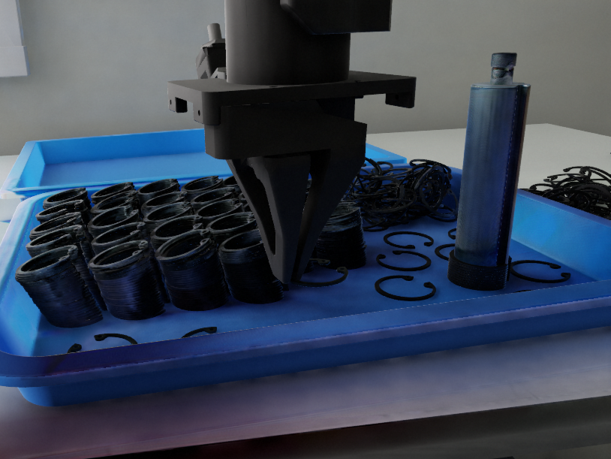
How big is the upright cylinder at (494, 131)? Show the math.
True size ~ 12.1 cm
Edges: (478, 265), (504, 52)
Size in the image = sqrt((504 - 478)**2 + (265 - 52)**2) = 215 px
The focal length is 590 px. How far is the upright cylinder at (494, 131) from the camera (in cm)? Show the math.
Depth = focal length * true size / size in the image = 590 * 12.1 / 215 = 33.2 cm
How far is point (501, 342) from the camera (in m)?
0.305
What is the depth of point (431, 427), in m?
0.249
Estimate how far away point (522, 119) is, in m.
0.328
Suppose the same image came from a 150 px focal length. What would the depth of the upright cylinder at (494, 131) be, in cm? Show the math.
Depth = focal length * true size / size in the image = 150 * 12.1 / 215 = 8.4 cm
